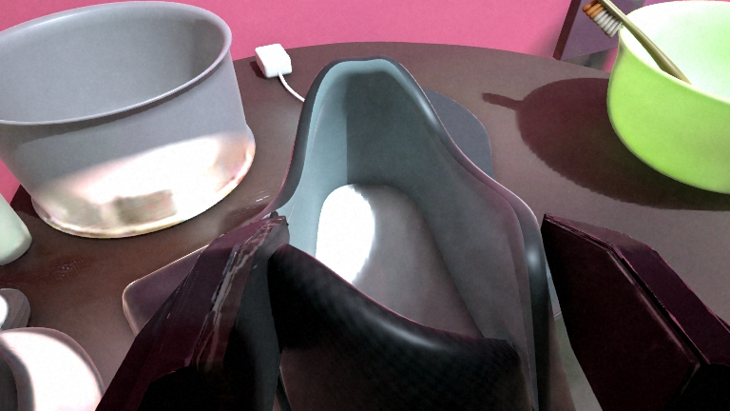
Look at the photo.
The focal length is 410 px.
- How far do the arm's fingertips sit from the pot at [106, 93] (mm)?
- ~373 mm
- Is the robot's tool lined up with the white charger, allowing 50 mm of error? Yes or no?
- No
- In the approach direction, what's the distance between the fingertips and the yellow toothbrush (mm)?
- ~256 mm
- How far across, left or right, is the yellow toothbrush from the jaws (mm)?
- Right: 171 mm
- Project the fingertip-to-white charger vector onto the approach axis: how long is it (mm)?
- ~356 mm
